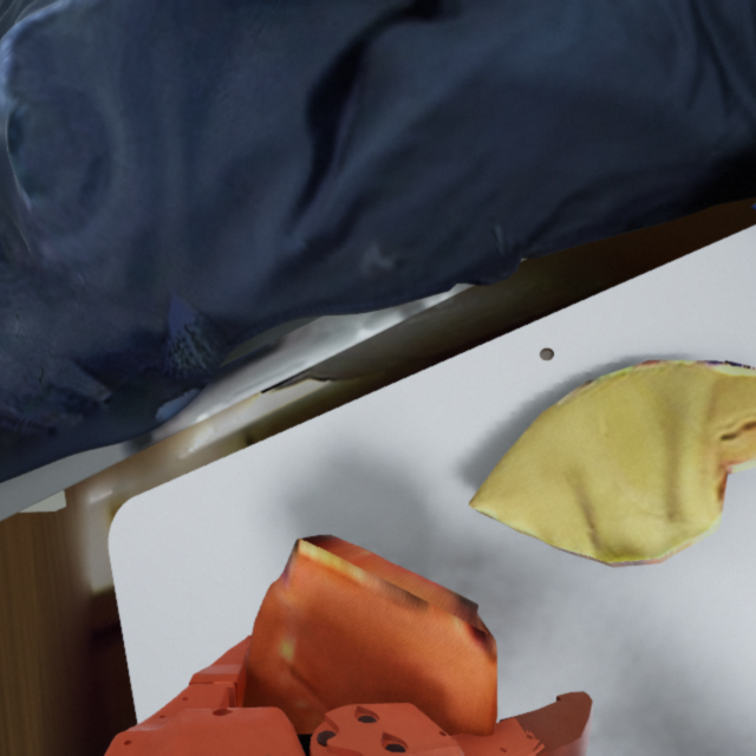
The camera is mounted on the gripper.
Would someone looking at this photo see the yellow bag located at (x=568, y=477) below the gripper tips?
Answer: no
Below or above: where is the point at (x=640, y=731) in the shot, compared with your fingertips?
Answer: below
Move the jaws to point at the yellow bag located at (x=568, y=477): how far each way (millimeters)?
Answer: 109 millimetres right, 52 millimetres up
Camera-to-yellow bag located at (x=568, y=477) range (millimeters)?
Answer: 221 millimetres
